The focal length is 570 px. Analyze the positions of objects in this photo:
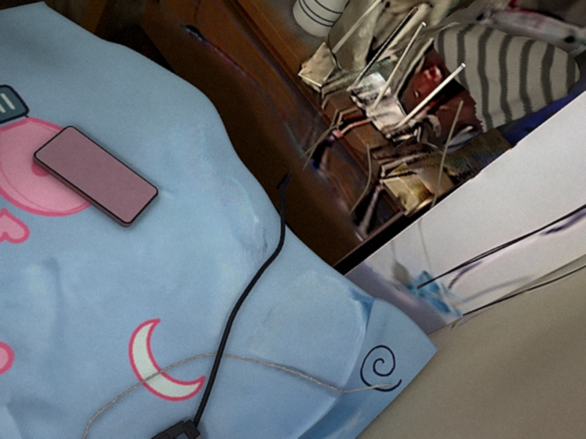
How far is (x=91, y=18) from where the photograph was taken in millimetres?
1301

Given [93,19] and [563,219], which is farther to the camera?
[93,19]

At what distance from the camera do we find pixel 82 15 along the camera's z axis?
1365mm

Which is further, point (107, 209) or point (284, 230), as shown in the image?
point (284, 230)

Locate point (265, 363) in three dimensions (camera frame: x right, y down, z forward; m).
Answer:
(-0.034, 0.174, 0.690)

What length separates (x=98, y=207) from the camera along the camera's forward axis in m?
0.684

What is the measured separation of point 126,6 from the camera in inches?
53.01

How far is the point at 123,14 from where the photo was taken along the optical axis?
1352 mm

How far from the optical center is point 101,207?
683mm

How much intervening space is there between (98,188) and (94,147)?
60 millimetres

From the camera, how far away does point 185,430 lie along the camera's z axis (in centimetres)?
59.9

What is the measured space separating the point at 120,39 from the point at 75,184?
0.881 m

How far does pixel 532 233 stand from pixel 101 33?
1.078 m

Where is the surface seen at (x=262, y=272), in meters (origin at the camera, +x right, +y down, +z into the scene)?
(-0.039, 0.068, 0.733)

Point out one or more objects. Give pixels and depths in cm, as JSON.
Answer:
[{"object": "black cable", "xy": [192, 434], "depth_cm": 59.9}, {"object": "smartphone", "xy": [85, 157], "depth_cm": 70.3}]

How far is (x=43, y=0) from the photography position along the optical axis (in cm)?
145.4

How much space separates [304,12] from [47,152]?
50.1cm

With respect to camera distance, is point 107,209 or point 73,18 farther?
point 73,18
